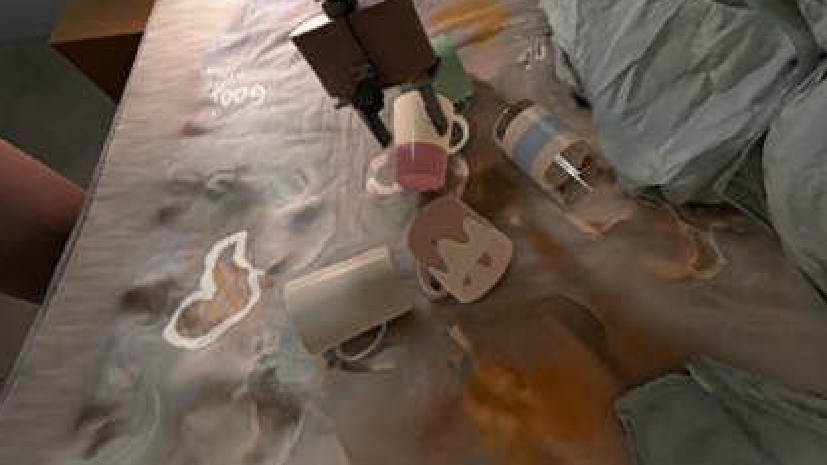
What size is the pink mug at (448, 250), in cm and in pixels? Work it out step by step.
Physical span ~ 11.6 cm
Opposite edges: (413, 221), (491, 286)
Apparent span = sqrt((491 - 413)**2 + (286 - 221)**2) = 102 px
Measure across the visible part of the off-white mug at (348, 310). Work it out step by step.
Physical span ~ 11.2 cm
Opposite edges: (294, 331), (405, 290)
Apparent span = sqrt((405 - 294)**2 + (331 - 290)**2) = 118 px
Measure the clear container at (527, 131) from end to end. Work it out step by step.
Physical span ~ 14.8 cm
Opposite edges: (503, 110), (593, 189)
Apparent span = sqrt((593 - 503)**2 + (189 - 110)**2) = 120 px
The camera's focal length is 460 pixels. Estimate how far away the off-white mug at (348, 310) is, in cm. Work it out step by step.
Distance = focal length * physical span / apparent span = 460 * 11.2 / 118 = 43.7 cm
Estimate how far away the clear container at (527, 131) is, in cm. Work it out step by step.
Distance = focal length * physical span / apparent span = 460 * 14.8 / 120 = 56.7 cm
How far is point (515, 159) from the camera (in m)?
0.566
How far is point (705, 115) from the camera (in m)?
0.511
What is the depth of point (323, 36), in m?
0.488
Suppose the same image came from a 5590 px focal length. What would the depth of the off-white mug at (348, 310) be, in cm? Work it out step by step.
Distance = focal length * physical span / apparent span = 5590 * 11.2 / 118 = 530.6 cm
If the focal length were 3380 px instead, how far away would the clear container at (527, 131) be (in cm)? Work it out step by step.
Distance = focal length * physical span / apparent span = 3380 * 14.8 / 120 = 416.9 cm
